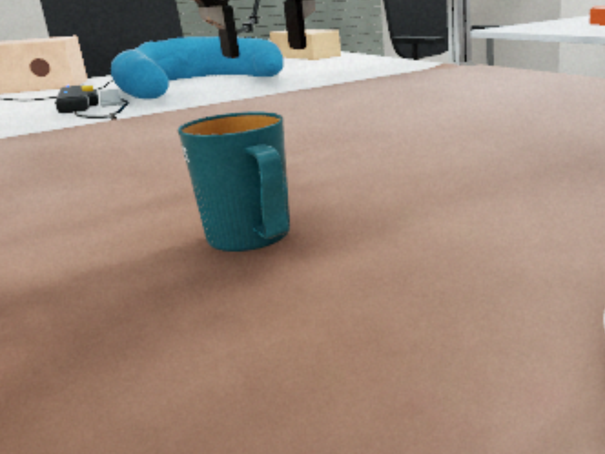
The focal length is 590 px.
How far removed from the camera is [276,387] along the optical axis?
321mm

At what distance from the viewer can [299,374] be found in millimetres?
327

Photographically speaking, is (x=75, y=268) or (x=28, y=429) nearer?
(x=28, y=429)

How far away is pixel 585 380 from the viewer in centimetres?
28.4

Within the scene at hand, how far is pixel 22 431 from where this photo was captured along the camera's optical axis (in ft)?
1.056

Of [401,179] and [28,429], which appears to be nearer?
[28,429]

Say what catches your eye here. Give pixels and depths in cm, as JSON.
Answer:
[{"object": "light brown box", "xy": [13, 59], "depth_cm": 152.3}, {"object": "blue curved cylinder", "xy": [170, 59], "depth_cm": 147.5}, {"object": "small black box", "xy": [68, 101], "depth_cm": 120.1}, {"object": "teal cup", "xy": [246, 144], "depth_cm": 45.1}]

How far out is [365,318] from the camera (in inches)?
14.57

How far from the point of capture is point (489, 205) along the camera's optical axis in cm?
51.6

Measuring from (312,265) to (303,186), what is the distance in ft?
0.619

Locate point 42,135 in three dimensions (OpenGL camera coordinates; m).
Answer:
(-0.395, 0.145, -1.003)

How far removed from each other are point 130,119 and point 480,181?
0.690 metres

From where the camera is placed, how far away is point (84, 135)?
97.4cm

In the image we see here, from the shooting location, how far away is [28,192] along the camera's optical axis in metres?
0.714

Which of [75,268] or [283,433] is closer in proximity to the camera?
[283,433]

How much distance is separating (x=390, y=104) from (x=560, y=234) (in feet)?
1.910

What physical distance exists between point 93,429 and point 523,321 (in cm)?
23.5

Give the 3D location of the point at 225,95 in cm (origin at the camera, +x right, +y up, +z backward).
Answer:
(-15.2, 27.2, -125.4)
